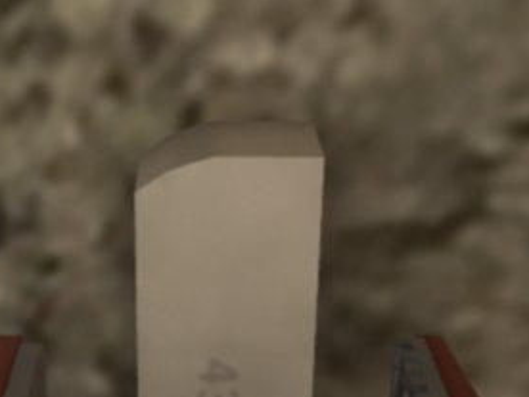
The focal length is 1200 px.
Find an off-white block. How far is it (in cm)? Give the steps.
Position in the image: (261, 219)
Edge pixels: (138, 351), (313, 351)
Span in the image = 313 − 138 = 175 px
Actual span ≈ 2.4 cm
Distance from the camera = focal length × actual span / span in the image = 1200 × 2.4 / 175 = 16.5 cm
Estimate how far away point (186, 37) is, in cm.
16.7
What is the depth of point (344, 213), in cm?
17.7
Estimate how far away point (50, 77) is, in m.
0.169
